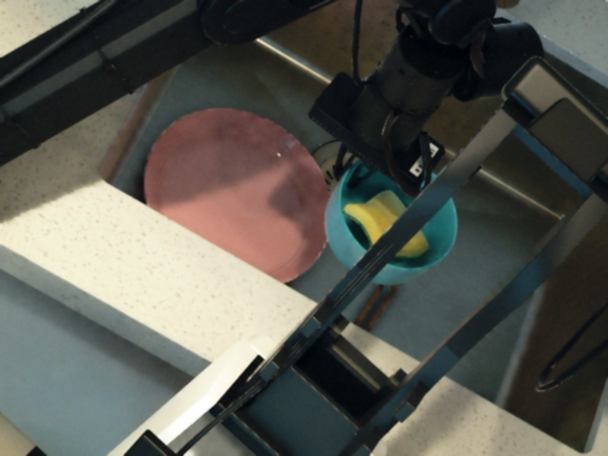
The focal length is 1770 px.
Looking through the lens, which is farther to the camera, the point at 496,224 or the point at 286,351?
the point at 496,224

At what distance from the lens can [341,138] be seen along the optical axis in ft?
4.725

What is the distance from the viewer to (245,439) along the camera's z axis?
116.0 cm

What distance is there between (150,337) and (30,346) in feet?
0.610

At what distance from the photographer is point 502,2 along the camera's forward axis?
5.512 ft

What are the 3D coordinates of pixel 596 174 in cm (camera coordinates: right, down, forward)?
(17.3, -3.2, 104.8)

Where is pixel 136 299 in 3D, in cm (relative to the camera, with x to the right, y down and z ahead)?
(-13.7, 5.9, 144.7)

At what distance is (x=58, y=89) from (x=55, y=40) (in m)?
0.034

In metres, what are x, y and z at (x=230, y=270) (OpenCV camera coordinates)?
(-0.062, 0.036, 1.493)

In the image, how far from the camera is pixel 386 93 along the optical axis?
4.487 feet

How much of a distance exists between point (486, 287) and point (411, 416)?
382 millimetres

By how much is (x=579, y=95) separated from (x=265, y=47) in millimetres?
855

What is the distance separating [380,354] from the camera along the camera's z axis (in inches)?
59.59

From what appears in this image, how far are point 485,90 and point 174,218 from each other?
0.464 m

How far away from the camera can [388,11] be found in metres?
1.791

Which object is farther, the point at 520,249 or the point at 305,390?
the point at 520,249

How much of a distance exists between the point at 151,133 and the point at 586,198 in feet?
2.630

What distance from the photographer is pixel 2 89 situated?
1199 mm

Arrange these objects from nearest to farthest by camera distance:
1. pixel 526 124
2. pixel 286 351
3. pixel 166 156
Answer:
1. pixel 526 124
2. pixel 286 351
3. pixel 166 156

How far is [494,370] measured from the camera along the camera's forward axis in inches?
71.34

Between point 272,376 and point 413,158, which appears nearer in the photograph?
point 272,376

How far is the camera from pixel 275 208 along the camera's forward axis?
1.790 meters

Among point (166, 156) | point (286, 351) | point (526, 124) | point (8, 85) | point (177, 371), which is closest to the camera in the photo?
point (526, 124)
